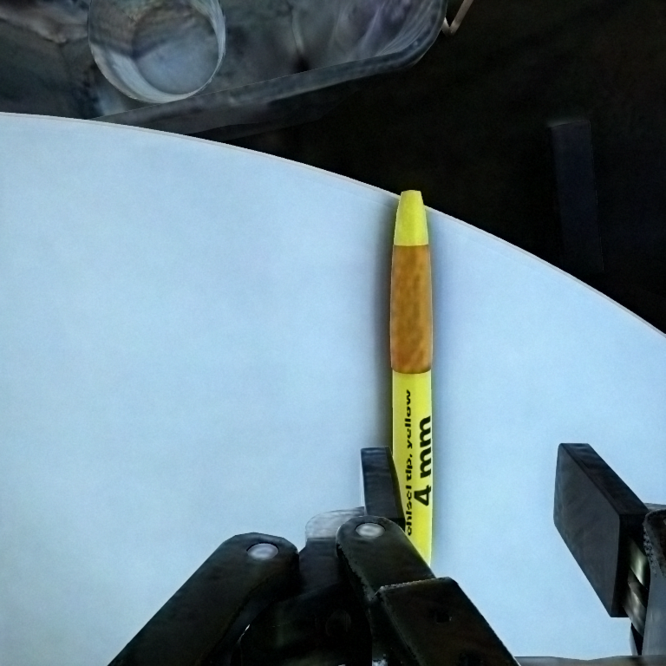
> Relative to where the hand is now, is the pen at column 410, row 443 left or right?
left
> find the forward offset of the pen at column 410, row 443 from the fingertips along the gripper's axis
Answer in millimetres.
31mm
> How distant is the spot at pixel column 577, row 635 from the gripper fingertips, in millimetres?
102mm
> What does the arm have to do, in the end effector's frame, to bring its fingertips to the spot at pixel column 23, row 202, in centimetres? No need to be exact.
left by 12cm; up by 6cm; forward by 4cm
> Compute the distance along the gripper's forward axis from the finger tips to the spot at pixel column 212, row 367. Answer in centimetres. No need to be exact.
4cm
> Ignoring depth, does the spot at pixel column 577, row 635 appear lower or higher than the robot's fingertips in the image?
lower
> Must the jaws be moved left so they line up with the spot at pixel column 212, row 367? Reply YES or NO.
YES
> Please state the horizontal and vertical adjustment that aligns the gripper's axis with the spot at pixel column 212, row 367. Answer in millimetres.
left by 68mm; up by 15mm
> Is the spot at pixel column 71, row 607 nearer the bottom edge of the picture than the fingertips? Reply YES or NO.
YES
